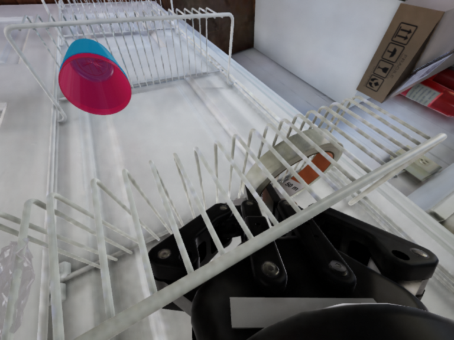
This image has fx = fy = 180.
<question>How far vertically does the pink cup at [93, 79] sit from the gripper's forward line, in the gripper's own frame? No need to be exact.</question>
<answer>Shift 12 centimetres up to line up.</answer>
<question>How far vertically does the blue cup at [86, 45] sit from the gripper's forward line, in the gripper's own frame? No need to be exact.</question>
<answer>Shift 15 centimetres up to line up.</answer>
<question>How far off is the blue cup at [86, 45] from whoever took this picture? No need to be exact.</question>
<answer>The camera is 23 centimetres from the blue cup at [86, 45].</answer>
